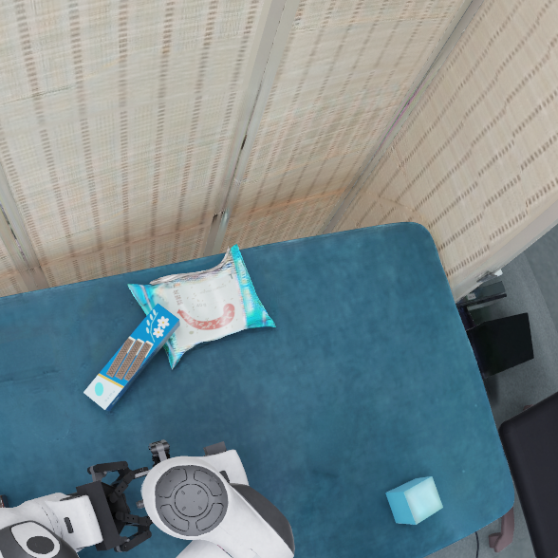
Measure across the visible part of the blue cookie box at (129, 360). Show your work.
True size ≈ 20.4 cm
Endpoints: (95, 402), (169, 312)
Size in pixels = √((169 − 95)² + (402 − 312)²) = 117 px
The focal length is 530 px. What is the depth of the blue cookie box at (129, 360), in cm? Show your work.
Depth = focal length × true size / size in pixels = 530 × 20.4 / 117 = 92.4 cm
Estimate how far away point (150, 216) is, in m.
1.146
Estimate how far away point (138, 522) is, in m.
0.722
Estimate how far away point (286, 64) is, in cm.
85.5
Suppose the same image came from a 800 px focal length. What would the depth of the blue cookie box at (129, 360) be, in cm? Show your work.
Depth = focal length × true size / size in pixels = 800 × 20.4 / 117 = 139.5 cm
